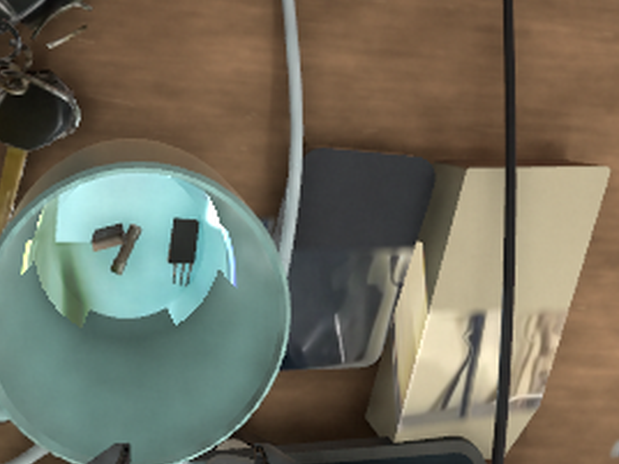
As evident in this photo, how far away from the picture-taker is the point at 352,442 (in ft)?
0.912

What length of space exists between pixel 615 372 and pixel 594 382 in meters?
0.011

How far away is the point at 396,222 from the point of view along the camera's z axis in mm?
275

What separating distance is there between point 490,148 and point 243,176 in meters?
0.108

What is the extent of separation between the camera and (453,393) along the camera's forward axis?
0.924 feet

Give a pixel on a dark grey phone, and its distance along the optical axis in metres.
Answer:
(375, 238), 0.274 metres

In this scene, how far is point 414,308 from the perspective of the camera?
281mm

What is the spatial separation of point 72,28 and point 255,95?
78mm

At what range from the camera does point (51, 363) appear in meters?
0.211

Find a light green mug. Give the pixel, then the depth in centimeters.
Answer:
(206, 347), 23.3 centimeters

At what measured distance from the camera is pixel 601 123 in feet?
1.004

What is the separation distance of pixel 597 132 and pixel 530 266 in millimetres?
74

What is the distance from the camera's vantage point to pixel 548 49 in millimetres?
291

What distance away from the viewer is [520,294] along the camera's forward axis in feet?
0.922

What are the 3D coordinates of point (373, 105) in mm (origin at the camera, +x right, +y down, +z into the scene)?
(25, -54, 273)

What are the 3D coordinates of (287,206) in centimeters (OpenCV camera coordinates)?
(-1.0, -1.1, 25.6)
